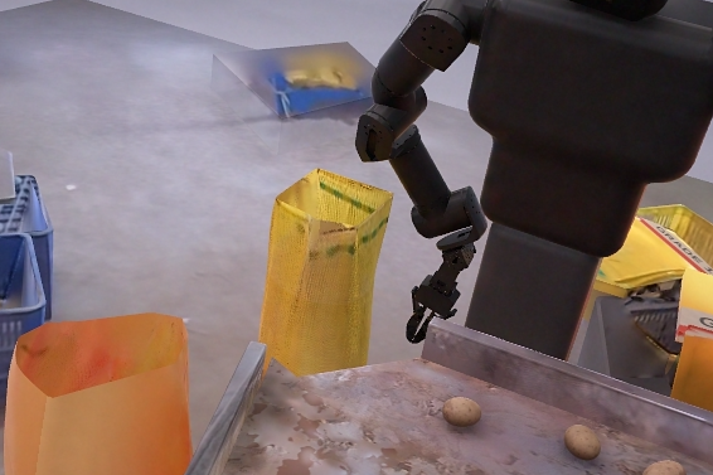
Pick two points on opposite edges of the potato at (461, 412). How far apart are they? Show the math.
True size ≈ 4.8 cm
Edge pixels: (442, 412), (480, 412)
Size in pixels = 480 - 442 = 38 px
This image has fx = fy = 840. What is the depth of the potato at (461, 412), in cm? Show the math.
Depth = focal length * true size / size in pixels = 840 * 4.8 / 38 = 106.1 cm
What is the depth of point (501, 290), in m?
1.400
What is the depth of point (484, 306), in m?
1.428
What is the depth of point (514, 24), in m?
1.172
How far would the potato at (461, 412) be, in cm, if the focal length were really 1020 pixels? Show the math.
Depth = focal length * true size / size in pixels = 1020 * 4.8 / 38 = 128.8 cm
